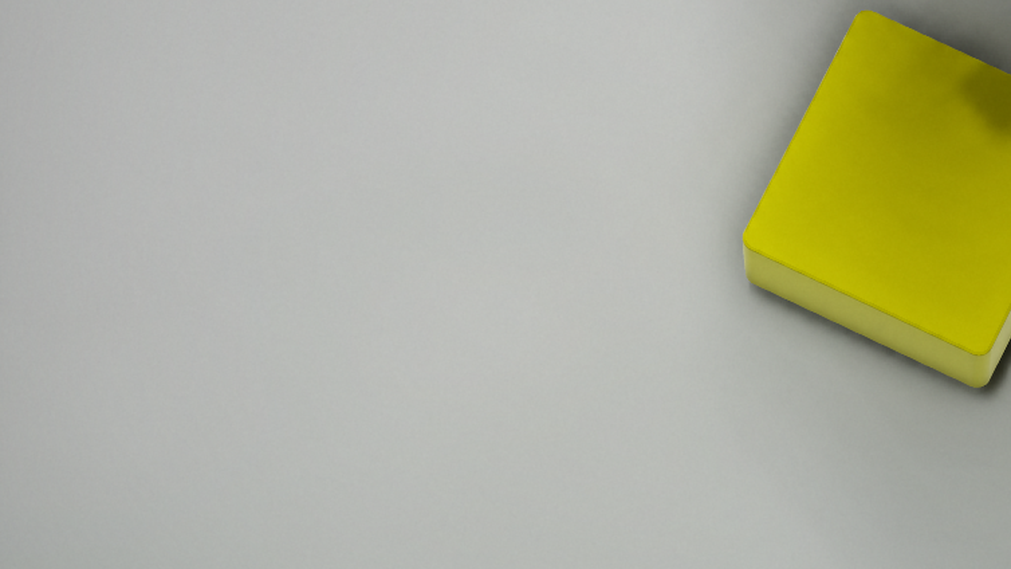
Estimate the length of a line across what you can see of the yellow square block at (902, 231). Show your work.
True size ≈ 3.3 cm
Edges: (853, 331), (987, 64)
Apparent size = sqrt((987 - 853)^2 + (331 - 64)^2) = 299 px
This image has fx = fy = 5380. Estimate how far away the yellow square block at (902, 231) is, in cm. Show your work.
Depth = focal length * true size / apparent size = 5380 * 3.3 / 299 = 59.4 cm
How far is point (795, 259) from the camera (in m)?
0.585
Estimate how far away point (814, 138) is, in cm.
58.9
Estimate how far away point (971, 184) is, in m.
0.587
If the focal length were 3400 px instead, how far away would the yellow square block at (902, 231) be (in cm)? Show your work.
Depth = focal length * true size / apparent size = 3400 * 3.3 / 299 = 37.5 cm
